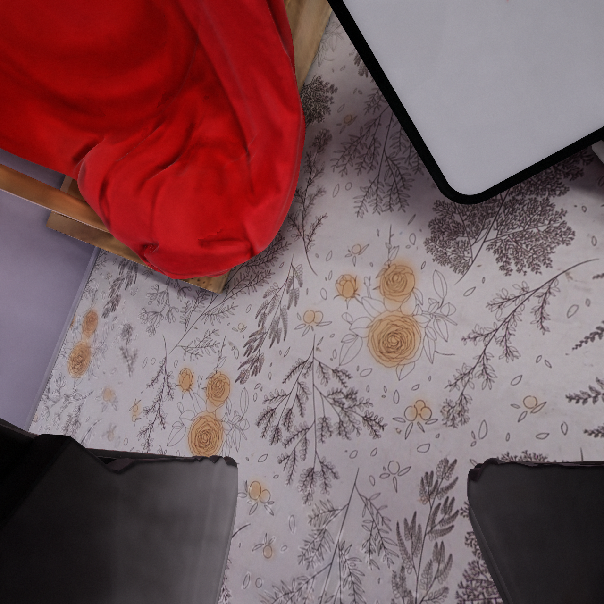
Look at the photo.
1. Distance between end-effector fingertips and the spot at (x=261, y=329)?
(A) 191 centimetres (B) 102 centimetres (C) 54 centimetres (D) 29 centimetres
D
2. How far apart are the jaw tips and the spot at (x=290, y=334)?
(A) 53 centimetres (B) 27 centimetres
B
3. would 20 centimetres of forward travel leave the gripper short of the spot at (x=314, y=137)
(A) No (B) Yes
B
4. How far above or below the gripper's pointing line is the spot at (x=314, y=137) in the wrist camera image?
(A) 4 centimetres up (B) 4 centimetres down
A
